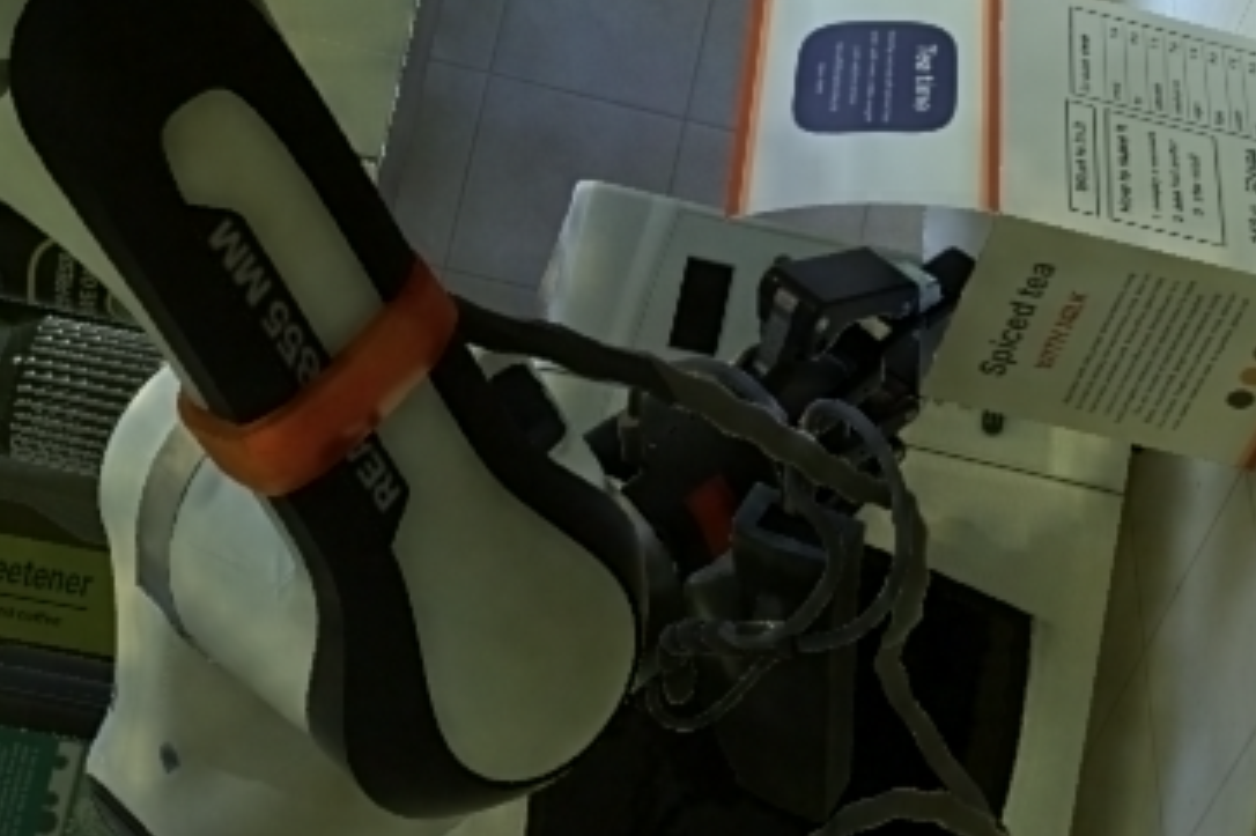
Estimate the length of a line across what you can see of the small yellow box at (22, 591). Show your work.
Actual size ≈ 4.6 cm
Edge pixels: (14, 638), (31, 541)
Apparent size = √((31 − 14)² + (638 − 541)²) = 98 px
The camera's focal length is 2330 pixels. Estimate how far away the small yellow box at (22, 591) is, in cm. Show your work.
Distance from the camera = focal length × actual size ÷ apparent size = 2330 × 4.6 ÷ 98 = 109.4 cm
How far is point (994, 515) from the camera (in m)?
0.924
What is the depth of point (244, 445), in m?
0.540
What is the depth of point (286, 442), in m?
0.542
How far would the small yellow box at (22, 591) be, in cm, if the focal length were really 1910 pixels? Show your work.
Distance from the camera = focal length × actual size ÷ apparent size = 1910 × 4.6 ÷ 98 = 89.7 cm
